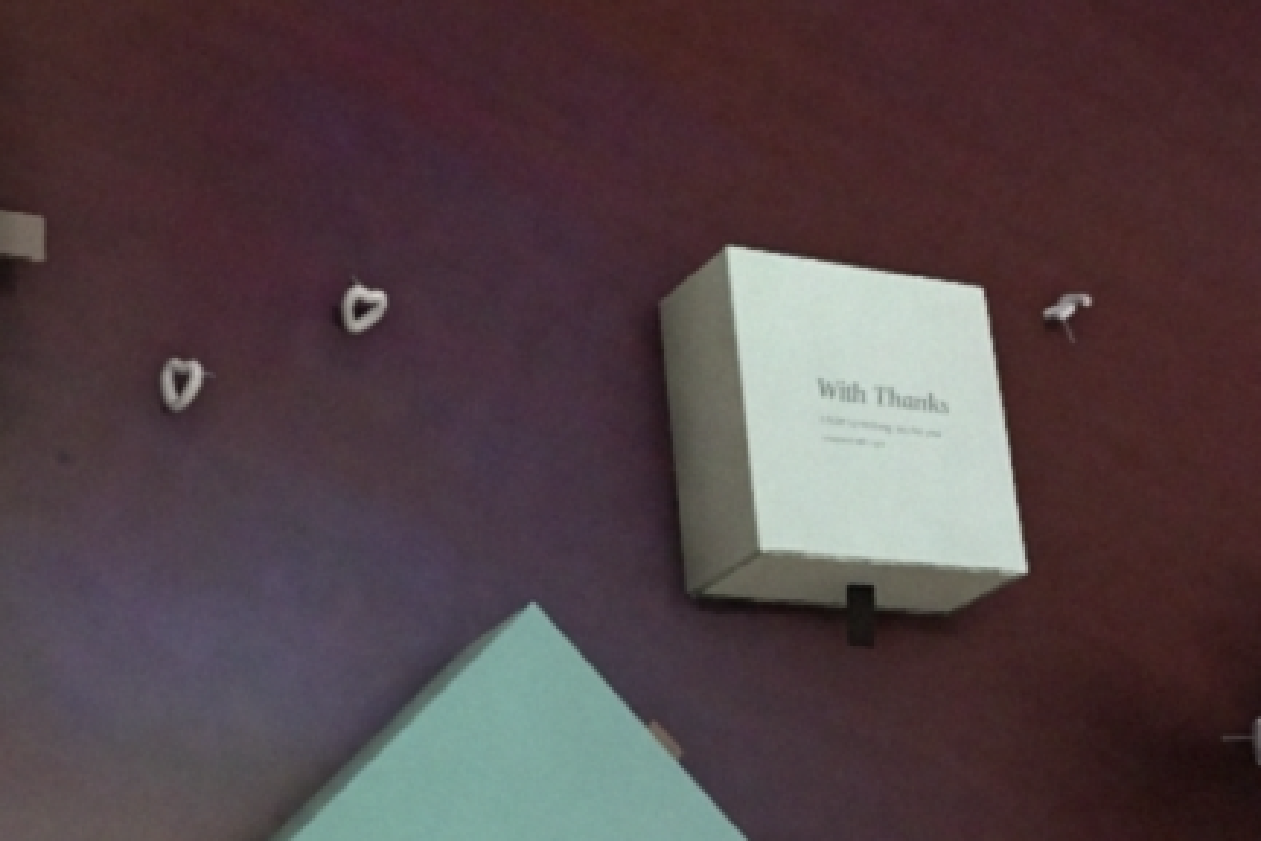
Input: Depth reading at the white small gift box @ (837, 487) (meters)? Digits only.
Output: 0.624
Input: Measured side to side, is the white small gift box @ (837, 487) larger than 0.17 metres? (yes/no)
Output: no
